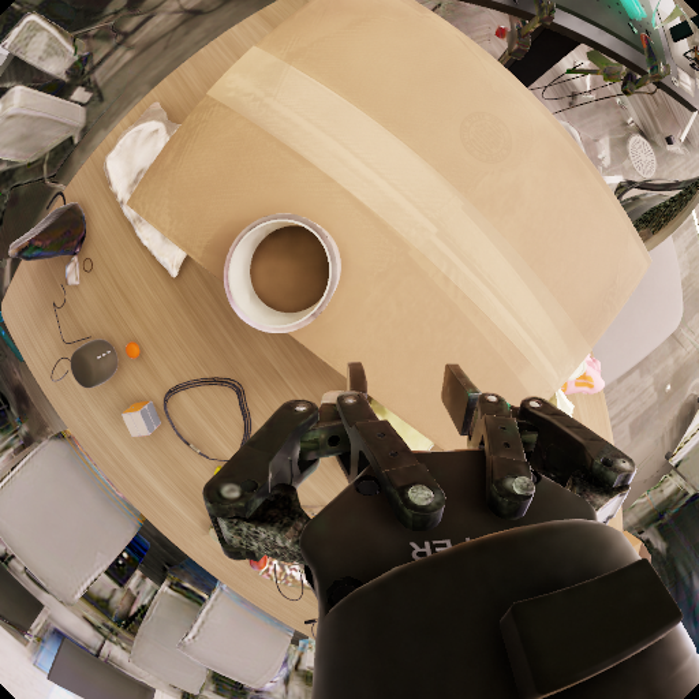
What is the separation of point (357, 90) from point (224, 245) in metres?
0.18

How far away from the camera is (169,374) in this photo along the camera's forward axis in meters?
0.59

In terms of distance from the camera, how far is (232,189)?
260mm

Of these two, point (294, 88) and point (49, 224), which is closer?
point (294, 88)

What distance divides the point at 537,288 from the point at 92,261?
759mm

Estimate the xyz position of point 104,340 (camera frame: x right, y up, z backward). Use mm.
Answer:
(-508, 18, -561)

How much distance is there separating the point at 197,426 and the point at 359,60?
26.35 inches

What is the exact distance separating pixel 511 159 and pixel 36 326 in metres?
0.99

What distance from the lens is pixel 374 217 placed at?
26.7 centimetres

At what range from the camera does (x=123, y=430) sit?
2.112 feet

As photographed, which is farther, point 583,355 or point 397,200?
point 583,355

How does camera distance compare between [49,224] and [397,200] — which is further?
[49,224]

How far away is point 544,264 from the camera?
0.27 m

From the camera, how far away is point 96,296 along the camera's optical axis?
54.9 cm

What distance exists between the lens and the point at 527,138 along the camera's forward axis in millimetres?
236

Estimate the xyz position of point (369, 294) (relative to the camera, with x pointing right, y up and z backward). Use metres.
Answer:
(0.017, 0.048, -0.287)

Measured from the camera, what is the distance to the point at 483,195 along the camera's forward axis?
25.7cm
